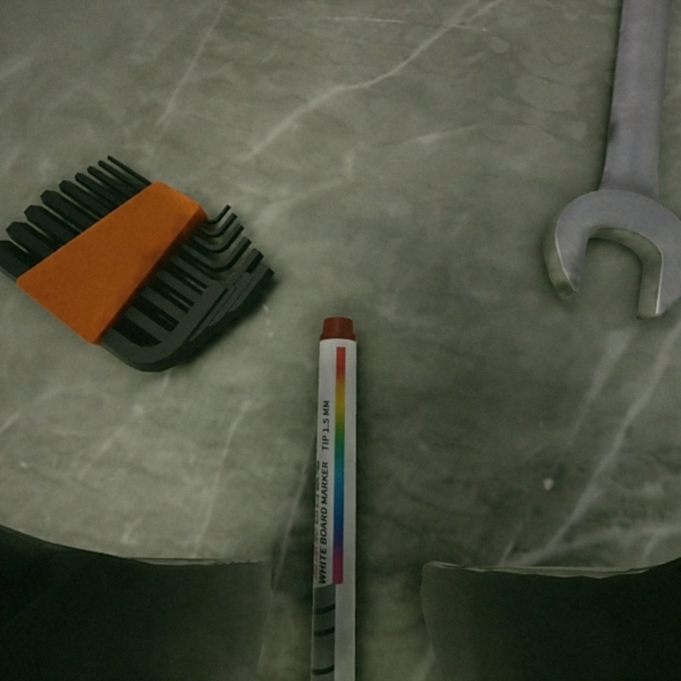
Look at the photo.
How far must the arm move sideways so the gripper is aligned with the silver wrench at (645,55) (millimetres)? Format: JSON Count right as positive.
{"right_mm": 103}
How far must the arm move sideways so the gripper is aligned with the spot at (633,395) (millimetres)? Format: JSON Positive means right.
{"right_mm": 85}
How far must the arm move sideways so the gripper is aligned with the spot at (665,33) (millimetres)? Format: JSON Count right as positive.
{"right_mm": 113}
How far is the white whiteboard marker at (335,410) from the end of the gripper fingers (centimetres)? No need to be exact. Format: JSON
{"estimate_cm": 3}
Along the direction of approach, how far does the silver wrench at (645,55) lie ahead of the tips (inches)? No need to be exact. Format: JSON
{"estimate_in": 2}
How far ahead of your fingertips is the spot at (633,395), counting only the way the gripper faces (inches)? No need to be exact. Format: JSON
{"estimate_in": 1}
